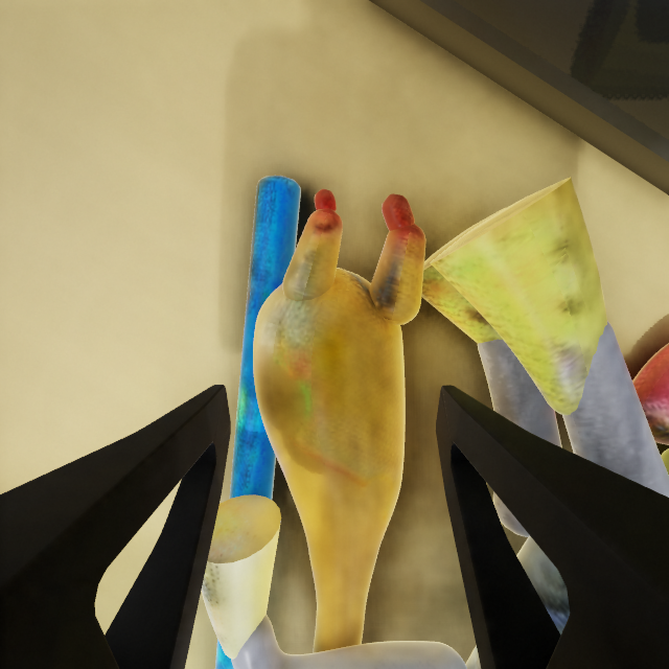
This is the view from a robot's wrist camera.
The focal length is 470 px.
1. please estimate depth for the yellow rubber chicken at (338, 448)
I'd say 11.6 centimetres.
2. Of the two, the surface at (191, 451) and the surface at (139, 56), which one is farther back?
The surface at (139, 56) is further away.
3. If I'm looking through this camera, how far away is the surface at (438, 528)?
Roughly 15.2 centimetres.
